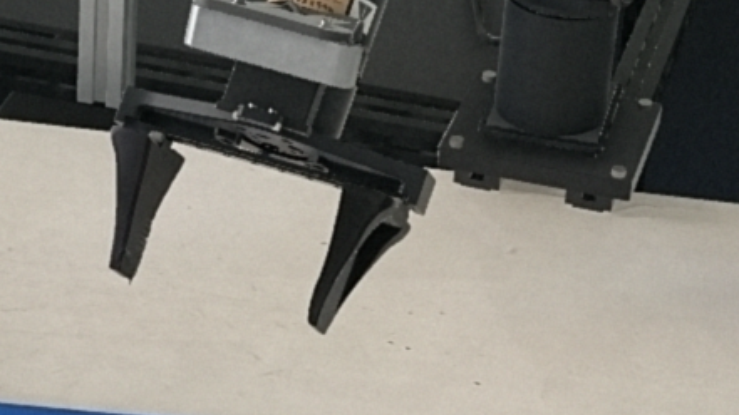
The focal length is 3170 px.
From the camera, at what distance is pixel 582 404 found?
1.794 metres

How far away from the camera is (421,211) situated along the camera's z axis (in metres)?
1.553

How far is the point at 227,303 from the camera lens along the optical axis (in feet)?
6.099

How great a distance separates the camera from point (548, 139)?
198.5 centimetres

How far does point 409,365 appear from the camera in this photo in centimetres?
181.6

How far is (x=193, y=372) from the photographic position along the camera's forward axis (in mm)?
1794

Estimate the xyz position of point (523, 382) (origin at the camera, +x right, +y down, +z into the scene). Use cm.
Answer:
(8.8, 10.0, 180.9)

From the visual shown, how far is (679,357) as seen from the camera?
6.050 feet

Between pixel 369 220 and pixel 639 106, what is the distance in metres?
0.555

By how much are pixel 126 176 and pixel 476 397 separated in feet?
1.018

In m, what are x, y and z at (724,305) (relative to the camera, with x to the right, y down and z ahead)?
(0.213, 0.059, 1.898)

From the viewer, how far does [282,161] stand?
5.151 feet

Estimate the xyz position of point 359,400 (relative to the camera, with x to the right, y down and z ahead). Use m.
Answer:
(-0.006, 0.108, 1.781)

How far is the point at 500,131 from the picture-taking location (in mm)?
1990
